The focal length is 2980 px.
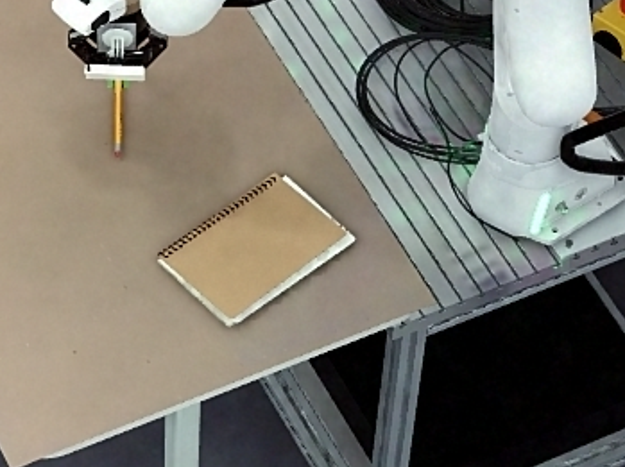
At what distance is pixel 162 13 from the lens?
3681 mm

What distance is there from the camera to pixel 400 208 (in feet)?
13.502

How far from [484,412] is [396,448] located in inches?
11.38

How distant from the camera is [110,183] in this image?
3.942 m

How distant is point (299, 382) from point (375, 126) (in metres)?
0.634

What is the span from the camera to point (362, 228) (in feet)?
12.851

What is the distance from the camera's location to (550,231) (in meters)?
4.083

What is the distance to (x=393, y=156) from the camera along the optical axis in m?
4.169

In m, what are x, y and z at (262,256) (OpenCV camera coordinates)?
(-0.065, 0.030, 3.865)

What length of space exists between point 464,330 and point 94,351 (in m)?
1.004

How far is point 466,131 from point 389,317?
46.5cm

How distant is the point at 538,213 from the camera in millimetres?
4049

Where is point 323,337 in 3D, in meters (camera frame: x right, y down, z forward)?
(0.014, 0.133, 3.808)

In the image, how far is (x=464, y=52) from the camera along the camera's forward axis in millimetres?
4284

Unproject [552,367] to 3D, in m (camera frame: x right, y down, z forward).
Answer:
(0.371, 0.208, 4.604)

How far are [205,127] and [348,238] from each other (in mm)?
267

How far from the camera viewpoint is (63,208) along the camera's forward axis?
3.913 m
